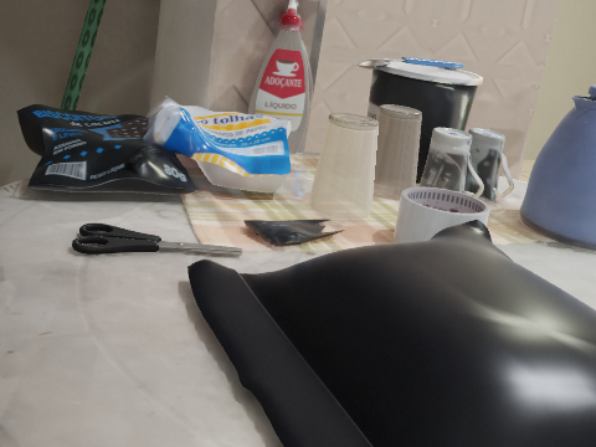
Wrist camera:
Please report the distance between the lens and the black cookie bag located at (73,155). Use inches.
31.4in.
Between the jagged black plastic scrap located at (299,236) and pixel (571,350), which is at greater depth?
The jagged black plastic scrap located at (299,236) is further away.
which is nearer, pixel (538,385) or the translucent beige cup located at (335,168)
The closer one is pixel (538,385).
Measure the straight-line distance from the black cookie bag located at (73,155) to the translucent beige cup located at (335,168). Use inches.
Around 10.4in.
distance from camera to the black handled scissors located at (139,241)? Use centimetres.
Maybe 67.2cm.
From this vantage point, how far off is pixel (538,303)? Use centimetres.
Its depth is about 49.7cm.
